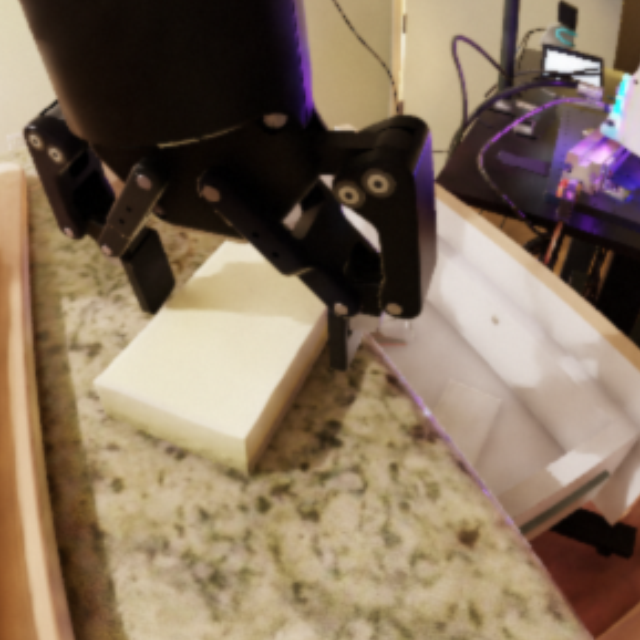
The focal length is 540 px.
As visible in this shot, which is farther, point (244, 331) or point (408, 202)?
point (244, 331)

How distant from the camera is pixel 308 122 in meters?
0.148

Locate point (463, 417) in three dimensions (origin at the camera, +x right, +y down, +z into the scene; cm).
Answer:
(10.6, 7.0, 37.9)

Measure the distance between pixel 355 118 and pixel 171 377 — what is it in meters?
1.912

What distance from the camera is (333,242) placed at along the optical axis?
0.174 m

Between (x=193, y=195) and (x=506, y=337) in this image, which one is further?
(x=506, y=337)

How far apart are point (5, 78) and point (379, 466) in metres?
1.619

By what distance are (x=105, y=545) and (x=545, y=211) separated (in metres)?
0.585

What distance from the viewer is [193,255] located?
305 millimetres

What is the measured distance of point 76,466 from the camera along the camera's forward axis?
19.4 centimetres

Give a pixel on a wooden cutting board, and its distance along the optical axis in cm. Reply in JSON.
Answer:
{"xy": [5, 568], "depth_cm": 14.2}

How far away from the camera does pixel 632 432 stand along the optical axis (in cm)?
30.4

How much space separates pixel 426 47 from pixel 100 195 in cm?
195.3

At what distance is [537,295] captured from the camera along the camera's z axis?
0.373m

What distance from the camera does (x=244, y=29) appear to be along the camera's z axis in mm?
107

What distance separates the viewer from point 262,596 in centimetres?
16.1

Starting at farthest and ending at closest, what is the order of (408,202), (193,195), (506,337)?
(506,337), (193,195), (408,202)

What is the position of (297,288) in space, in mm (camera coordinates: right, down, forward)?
(-10, -14, 248)
